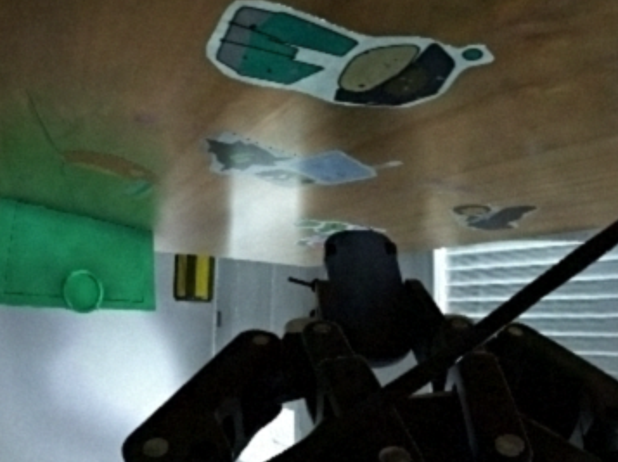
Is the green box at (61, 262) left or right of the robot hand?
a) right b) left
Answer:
b
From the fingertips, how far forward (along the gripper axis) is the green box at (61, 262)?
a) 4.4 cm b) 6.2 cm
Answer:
b
